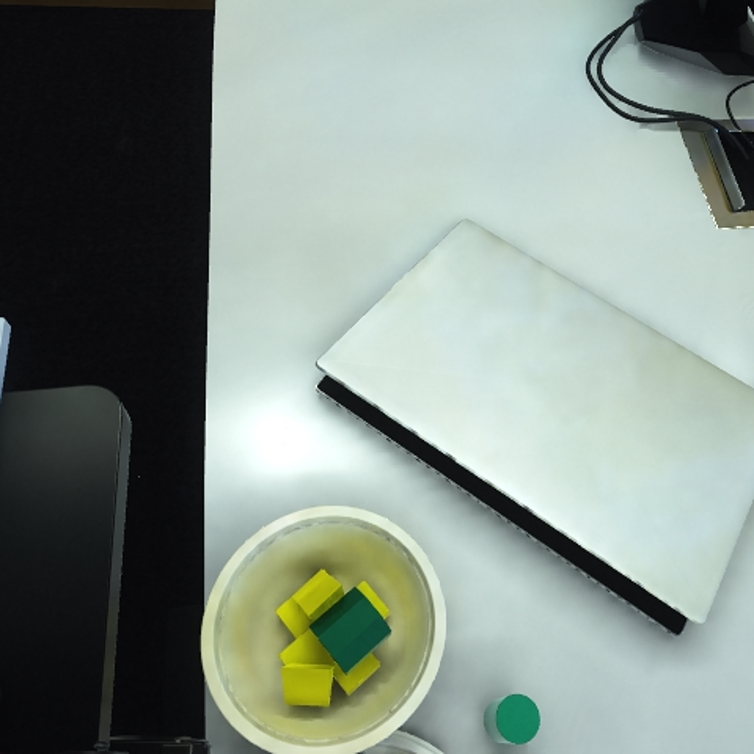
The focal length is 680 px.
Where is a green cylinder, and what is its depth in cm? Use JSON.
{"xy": [516, 723], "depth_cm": 42.7}
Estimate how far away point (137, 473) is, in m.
1.27
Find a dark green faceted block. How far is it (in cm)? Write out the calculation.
Position in the image: (340, 630)
Edge pixels: (327, 651), (375, 609)
Span in pixels = √((375 - 327)² + (651 - 609)²) = 64 px
Real span ≈ 3.9 cm
Distance from the camera = focal length × real span / span in pixels = 680 × 3.9 / 64 = 41.4 cm
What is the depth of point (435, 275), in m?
0.61
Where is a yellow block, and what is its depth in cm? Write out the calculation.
Position in the image: (313, 677)
Edge pixels: (282, 683), (331, 685)
Span in pixels = √((331 - 282)² + (685 - 683)²) = 49 px
Real span ≈ 3.0 cm
Distance from the camera = focal length × real span / span in pixels = 680 × 3.0 / 49 = 41.6 cm
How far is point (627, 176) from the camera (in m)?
0.74
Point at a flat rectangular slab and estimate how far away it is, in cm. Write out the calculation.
Position in the image: (450, 341)
Edge pixels: (389, 289), (741, 530)
Span in pixels = √((741 - 389)² + (530 - 289)²) = 427 px
Real span ≈ 34.4 cm
Distance from the camera = focal length × real span / span in pixels = 680 × 34.4 / 427 = 54.8 cm
